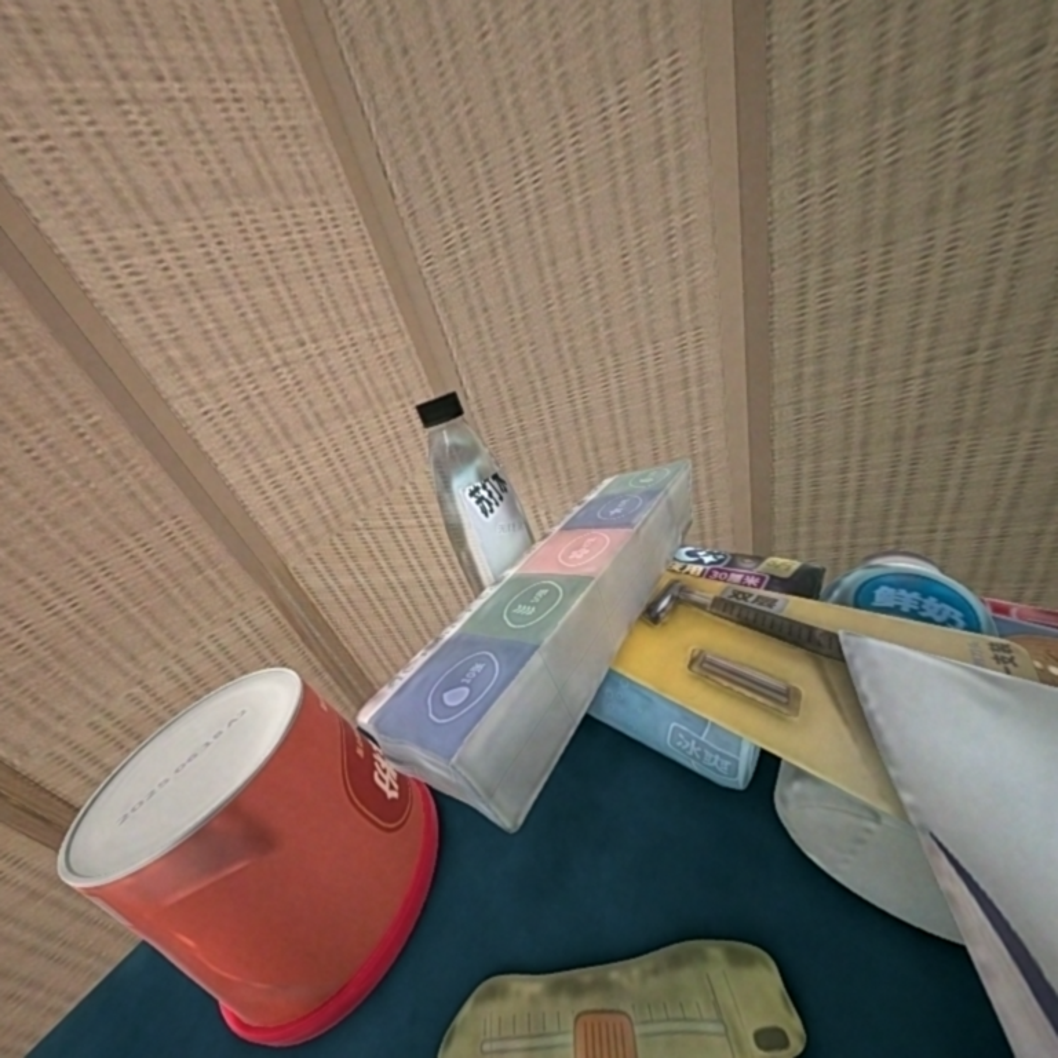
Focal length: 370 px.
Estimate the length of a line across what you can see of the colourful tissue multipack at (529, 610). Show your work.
Real size ≈ 22.6 cm
Endpoints: (430, 785), (604, 479)
Size in the image = √((604 − 430)² + (785 − 479)²) = 352 px
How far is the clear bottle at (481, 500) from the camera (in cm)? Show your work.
Real size ≈ 5.7 cm
Endpoints: (442, 517), (513, 487)
Size in the image = √((513 − 442)² + (517 − 487)²) = 77 px
Depth = focal length × real size ÷ size in the image = 370 × 5.7 ÷ 77 = 27.4 cm
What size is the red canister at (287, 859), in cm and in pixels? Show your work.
Real size ≈ 14.0 cm
Endpoints: (139, 745), (384, 935)
Size in the image = √((384 − 139)² + (935 − 745)²) = 310 px
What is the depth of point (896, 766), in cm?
11.3
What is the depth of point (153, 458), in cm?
63.8
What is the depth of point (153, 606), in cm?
67.4
